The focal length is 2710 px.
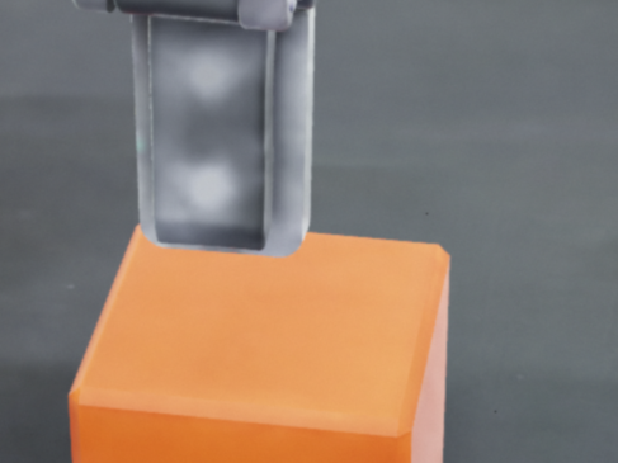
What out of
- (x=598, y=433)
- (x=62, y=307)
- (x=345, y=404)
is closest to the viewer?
(x=345, y=404)

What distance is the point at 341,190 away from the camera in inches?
20.88

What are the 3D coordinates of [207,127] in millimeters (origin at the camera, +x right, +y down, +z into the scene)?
(-12, -13, 327)

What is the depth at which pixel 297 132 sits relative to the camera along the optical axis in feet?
1.09

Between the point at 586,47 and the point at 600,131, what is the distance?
0.04 meters

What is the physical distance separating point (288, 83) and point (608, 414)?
15.7cm

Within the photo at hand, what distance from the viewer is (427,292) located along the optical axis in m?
0.41

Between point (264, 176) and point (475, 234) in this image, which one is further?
point (475, 234)

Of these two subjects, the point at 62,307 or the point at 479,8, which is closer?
the point at 62,307

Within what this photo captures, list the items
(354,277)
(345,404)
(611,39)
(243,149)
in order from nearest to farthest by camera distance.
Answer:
1. (243,149)
2. (345,404)
3. (354,277)
4. (611,39)

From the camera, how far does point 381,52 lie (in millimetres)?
578

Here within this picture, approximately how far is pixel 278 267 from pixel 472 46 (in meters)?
0.18

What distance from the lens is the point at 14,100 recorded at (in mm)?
559

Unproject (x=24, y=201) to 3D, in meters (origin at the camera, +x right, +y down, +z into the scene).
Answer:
(-0.055, -0.006, 0.526)

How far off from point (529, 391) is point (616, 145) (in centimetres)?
8.8

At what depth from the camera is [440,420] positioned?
0.43m

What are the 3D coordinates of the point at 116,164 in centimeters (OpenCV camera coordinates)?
(-3.8, -1.3, 53.8)

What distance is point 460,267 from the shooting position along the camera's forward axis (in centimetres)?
50.8

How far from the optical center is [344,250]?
0.42 m

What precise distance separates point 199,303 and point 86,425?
1.12 inches

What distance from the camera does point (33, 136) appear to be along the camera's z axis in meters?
0.55

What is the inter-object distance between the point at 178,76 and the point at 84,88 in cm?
24.2

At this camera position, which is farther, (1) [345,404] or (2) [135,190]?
(2) [135,190]
